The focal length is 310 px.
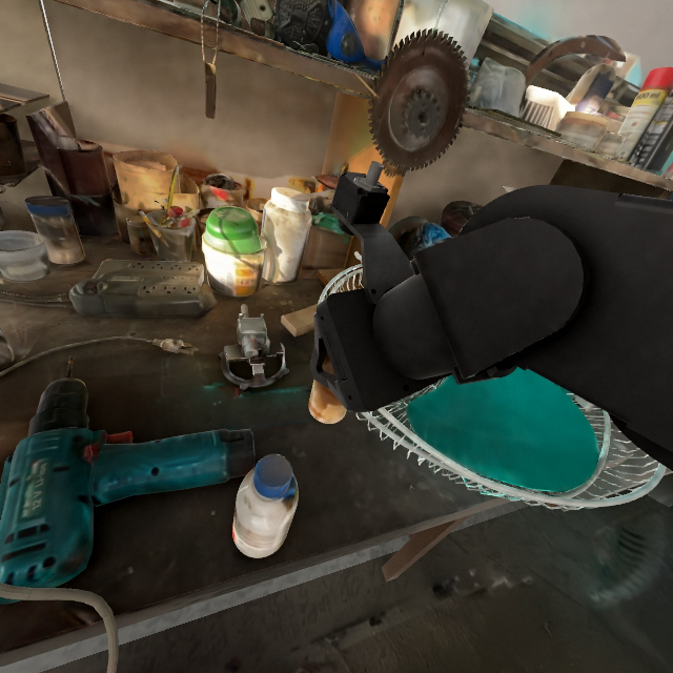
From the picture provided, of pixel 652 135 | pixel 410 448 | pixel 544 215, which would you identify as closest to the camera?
pixel 544 215

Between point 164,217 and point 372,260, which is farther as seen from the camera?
point 164,217

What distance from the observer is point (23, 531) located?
0.21 m

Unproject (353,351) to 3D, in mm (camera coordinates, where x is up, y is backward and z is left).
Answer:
(-8, -159, -9)

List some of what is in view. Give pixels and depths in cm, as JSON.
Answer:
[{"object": "translucent cup", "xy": [19, 265], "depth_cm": 44.4}, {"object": "tall white jar", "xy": [280, 228], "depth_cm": 55.1}, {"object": "power strip", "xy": [185, 279], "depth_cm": 50.1}, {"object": "teal cordless drill", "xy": [68, 466], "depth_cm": 24.4}, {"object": "circular saw blade", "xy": [430, 64], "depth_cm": 44.7}, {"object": "white wire fan cage", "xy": [637, 491], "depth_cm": 27.7}]

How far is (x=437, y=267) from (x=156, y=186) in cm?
63.3

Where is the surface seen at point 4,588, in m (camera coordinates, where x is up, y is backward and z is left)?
(-0.134, -0.162, 0.176)

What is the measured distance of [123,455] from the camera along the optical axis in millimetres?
263

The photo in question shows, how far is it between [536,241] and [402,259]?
0.11 metres

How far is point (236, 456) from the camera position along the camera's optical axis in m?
0.29

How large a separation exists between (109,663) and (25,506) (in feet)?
0.39

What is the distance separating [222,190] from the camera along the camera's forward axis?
642mm

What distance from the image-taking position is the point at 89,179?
0.56 m

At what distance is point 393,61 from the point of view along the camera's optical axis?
0.43 m

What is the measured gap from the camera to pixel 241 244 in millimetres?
492

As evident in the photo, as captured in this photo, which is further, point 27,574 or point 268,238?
point 268,238

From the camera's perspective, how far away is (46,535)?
21.1 cm

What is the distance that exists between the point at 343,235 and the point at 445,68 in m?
0.31
